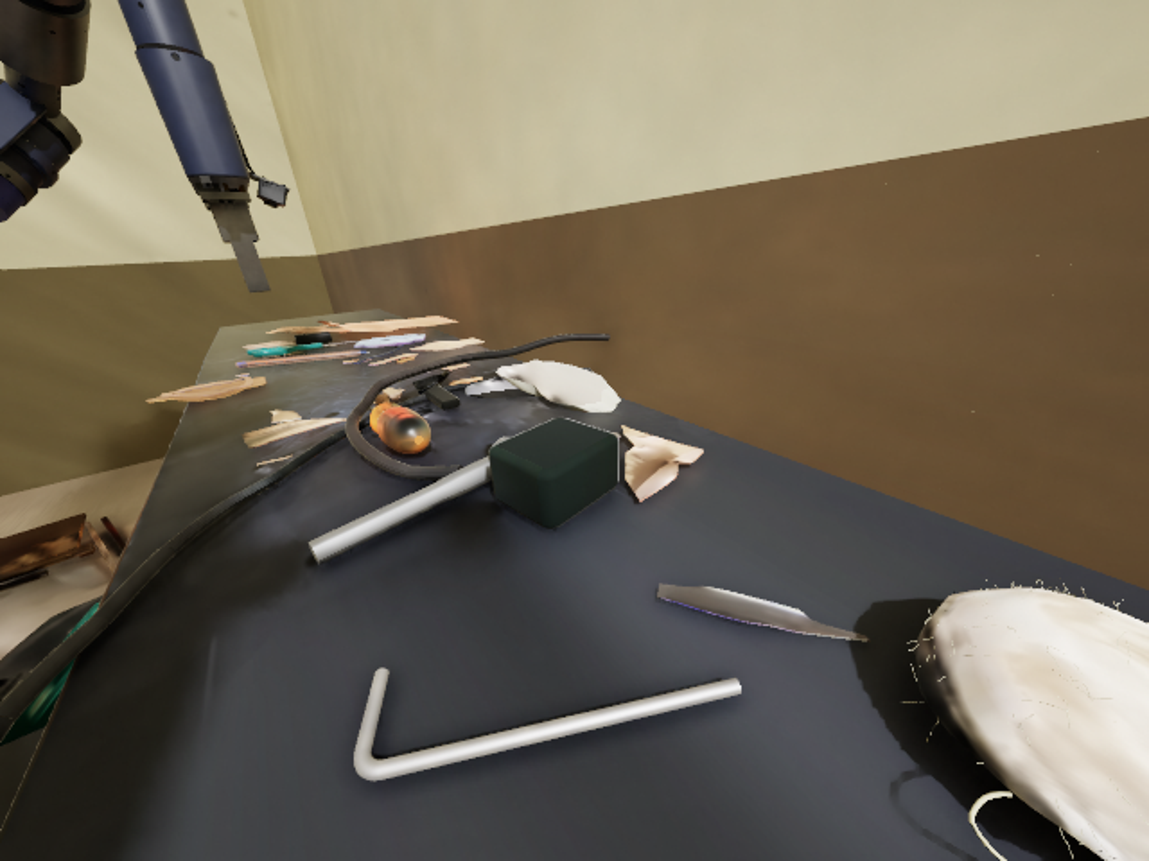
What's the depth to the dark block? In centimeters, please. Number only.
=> 18.8
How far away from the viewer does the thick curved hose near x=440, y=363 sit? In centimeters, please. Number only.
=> 37.6
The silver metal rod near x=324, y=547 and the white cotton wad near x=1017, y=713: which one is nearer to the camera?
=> white cotton wad
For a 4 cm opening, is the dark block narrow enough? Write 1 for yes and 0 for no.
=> 0
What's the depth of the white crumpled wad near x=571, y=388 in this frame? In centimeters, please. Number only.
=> 33.8
